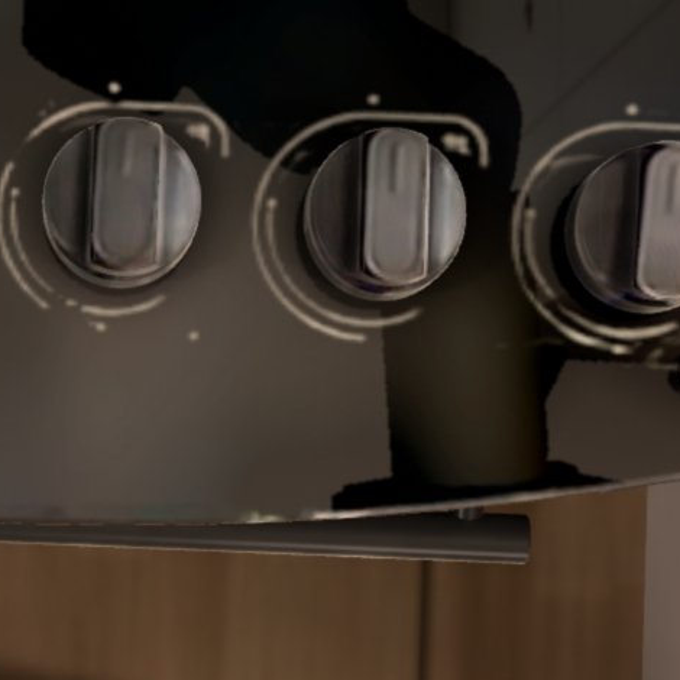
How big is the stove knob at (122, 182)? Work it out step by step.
Physical size ≈ 4.4 cm
Edge pixels: (122, 117), (122, 287)
Size in pixels = 287 - 117 = 170 px
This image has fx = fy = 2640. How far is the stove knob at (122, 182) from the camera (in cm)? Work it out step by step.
Depth = focal length × physical size / size in pixels = 2640 × 4.4 / 170 = 68.3 cm
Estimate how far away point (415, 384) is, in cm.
68.3
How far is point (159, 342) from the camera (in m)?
0.684
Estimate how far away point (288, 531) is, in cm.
85.0
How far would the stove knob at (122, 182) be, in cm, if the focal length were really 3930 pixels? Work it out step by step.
Depth = focal length × physical size / size in pixels = 3930 × 4.4 / 170 = 101.7 cm
